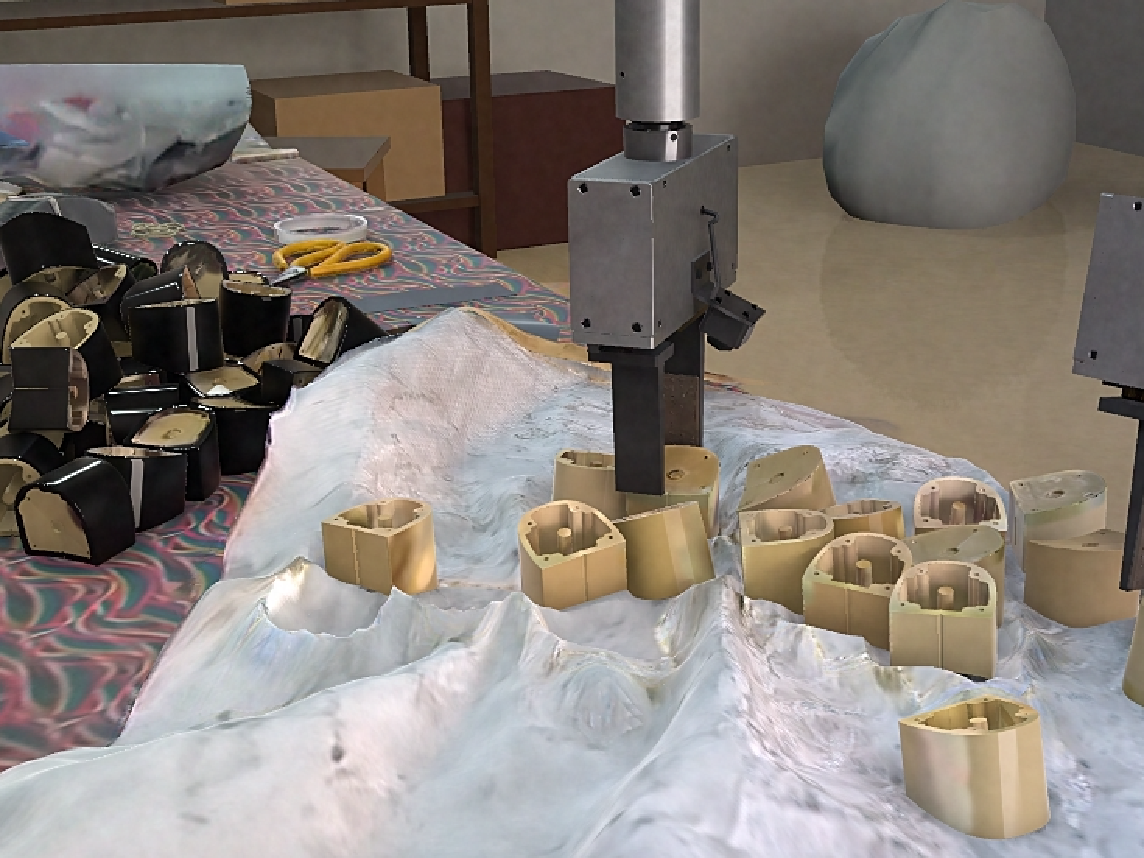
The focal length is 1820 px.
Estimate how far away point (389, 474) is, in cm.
101.7
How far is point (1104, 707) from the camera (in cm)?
79.1
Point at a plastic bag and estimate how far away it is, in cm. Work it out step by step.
Location: (173, 136)
Edge pixels: (92, 63), (92, 188)
Size in pixels = 188 - 63 = 125 px
Physical size ≈ 13.1 cm
Distance from the camera = focal length × physical size / size in pixels = 1820 × 13.1 / 125 = 190.7 cm
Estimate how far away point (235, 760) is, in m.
0.691
